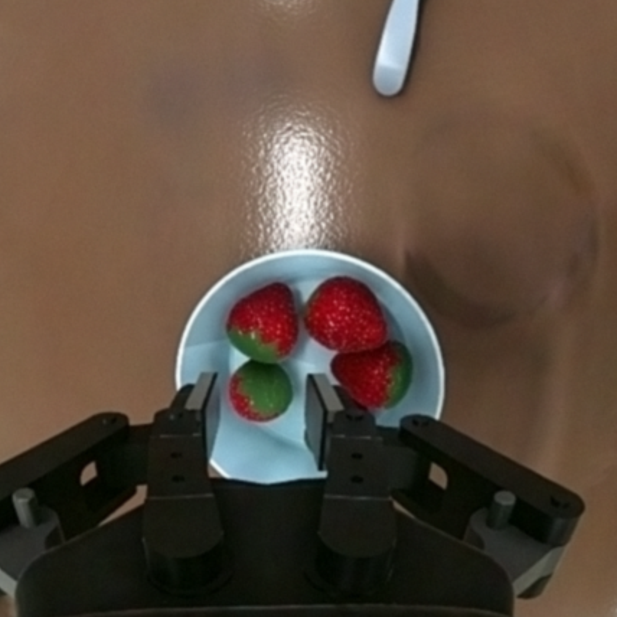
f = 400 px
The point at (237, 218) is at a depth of 21.0 centimetres.
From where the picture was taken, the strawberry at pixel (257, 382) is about 18.6 centimetres away.
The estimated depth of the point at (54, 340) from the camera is 23.9 centimetres.
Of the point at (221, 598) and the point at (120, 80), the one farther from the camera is the point at (120, 80).
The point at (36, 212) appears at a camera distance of 22.9 centimetres.
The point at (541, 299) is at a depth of 19.3 centimetres.
